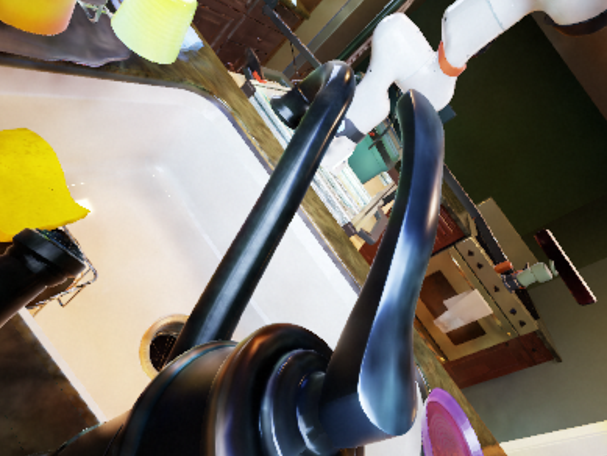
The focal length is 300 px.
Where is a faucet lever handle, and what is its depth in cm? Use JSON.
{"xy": [379, 397], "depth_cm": 6.2}
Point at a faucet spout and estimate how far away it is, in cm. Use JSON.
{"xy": [214, 320], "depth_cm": 13.2}
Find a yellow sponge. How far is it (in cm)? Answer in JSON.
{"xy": [0, 164], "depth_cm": 30.0}
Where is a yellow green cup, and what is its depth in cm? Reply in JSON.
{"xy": [147, 14], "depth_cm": 35.1}
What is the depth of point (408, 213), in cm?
8.2
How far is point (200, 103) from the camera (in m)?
0.570
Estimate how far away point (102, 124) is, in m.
0.461
